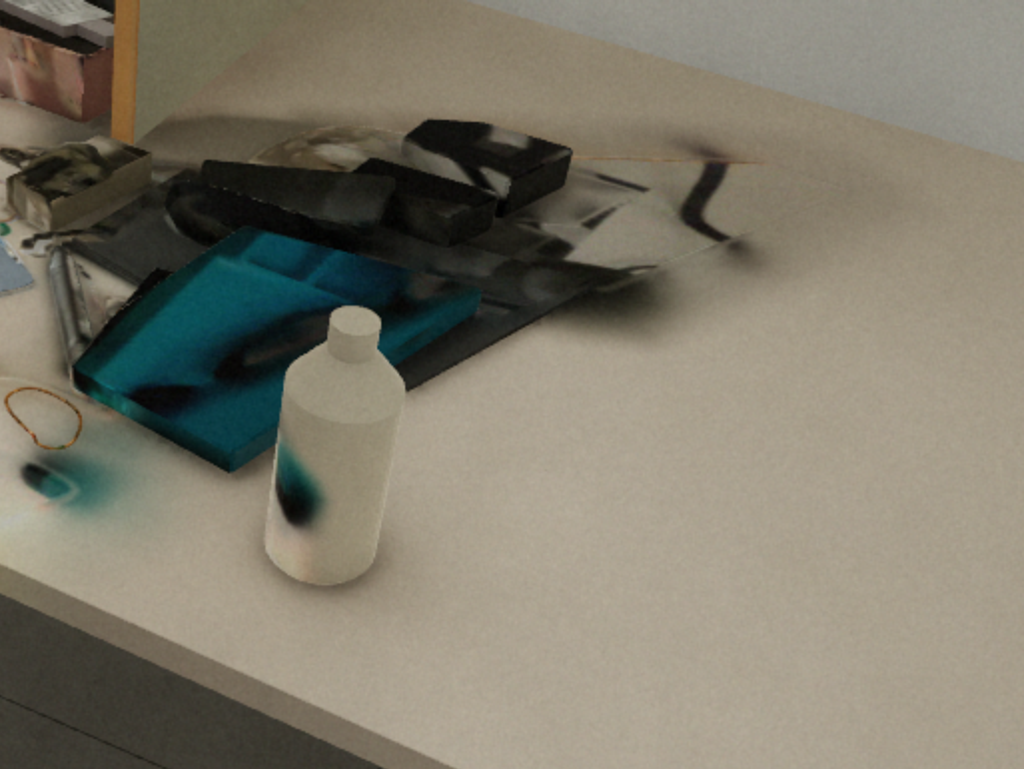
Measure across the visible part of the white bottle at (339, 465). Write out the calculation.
Physical size ~ 5.3 cm
Edges: (275, 456), (391, 473)
Apparent size = sqrt((391 - 275)**2 + (473 - 456)**2) = 117 px
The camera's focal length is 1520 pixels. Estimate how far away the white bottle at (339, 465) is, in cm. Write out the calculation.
Distance = focal length * physical size / apparent size = 1520 * 5.3 / 117 = 68.9 cm
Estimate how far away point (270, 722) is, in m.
1.589
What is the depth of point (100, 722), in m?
1.561
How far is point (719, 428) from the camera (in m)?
0.853
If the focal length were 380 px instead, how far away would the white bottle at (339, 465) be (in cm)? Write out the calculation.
Distance = focal length * physical size / apparent size = 380 * 5.3 / 117 = 17.2 cm
